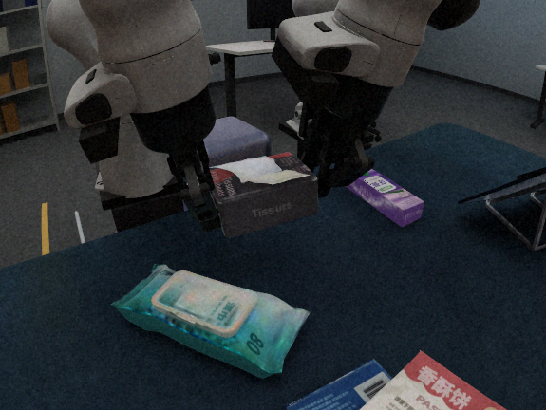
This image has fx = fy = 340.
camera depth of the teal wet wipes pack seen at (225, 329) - 319 mm
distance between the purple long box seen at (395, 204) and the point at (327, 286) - 196 mm
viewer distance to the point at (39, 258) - 461 mm
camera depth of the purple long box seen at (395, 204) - 543 mm
